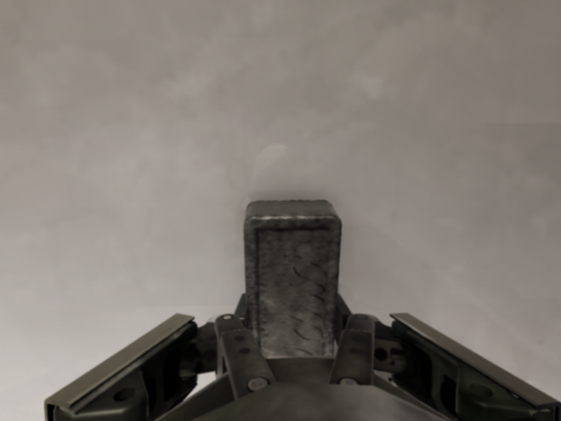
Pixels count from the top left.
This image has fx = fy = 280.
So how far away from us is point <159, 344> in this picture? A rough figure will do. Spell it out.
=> eleven centimetres
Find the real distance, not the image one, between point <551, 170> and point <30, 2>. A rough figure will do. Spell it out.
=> thirty-three centimetres
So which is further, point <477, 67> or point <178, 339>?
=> point <477, 67>
